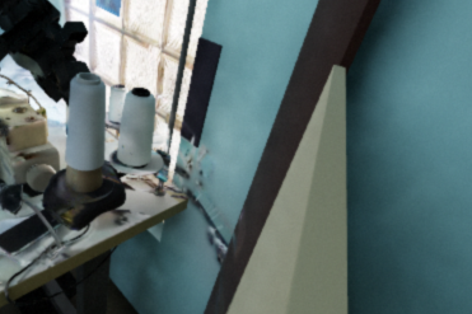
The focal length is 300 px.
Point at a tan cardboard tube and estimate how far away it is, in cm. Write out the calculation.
Pixel: (73, 182)
Endpoints: (65, 178), (102, 179)
Size in pixels = √((102 - 65)² + (179 - 178)²) = 37 px
Physical size ≈ 6.8 cm
Distance = focal length × physical size / size in pixels = 300 × 6.8 / 37 = 55.1 cm
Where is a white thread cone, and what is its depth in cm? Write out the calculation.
Pixel: (139, 131)
Endpoints: (132, 168), (141, 87)
Size in pixels = √((141 - 132)² + (168 - 87)²) = 81 px
Physical size ≈ 17.7 cm
Distance = focal length × physical size / size in pixels = 300 × 17.7 / 81 = 65.6 cm
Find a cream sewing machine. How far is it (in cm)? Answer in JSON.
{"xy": [33, 141], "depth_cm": 73.6}
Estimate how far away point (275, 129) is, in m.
0.597
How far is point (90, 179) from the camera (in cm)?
57.2
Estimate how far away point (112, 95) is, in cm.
84.9
